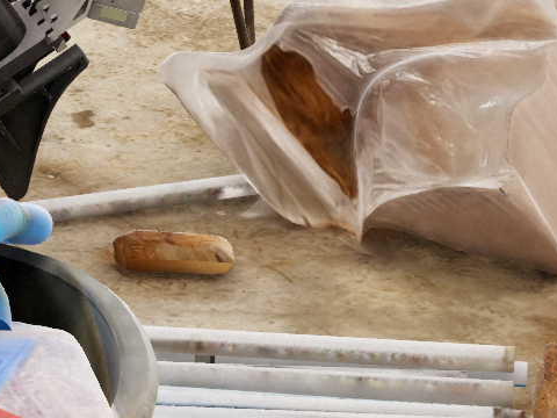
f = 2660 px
Quick one: depth of the brown chunk seen at (144,245)? Give it in meters. -> The brown chunk seen at (144,245) has a depth from the camera of 1.85 m.
Distance from camera: which is greater, the white pipe seen at (136,199) or the surface at (333,391)? -> Seen from the camera, of the white pipe seen at (136,199) and the surface at (333,391) the further one is the white pipe seen at (136,199).
How far does the surface at (556,136) lie from the point of view of this shot? Give it in meters. -> The z-distance from the camera to the surface at (556,136) is 1.88 m.
What depth does the camera see the surface at (86,345) at? Give it in meters. -> The surface at (86,345) appears at a camera distance of 1.40 m.
what depth is the surface at (518,113) at
Give it in meters. -> The image puts the surface at (518,113) at a depth of 1.84 m.
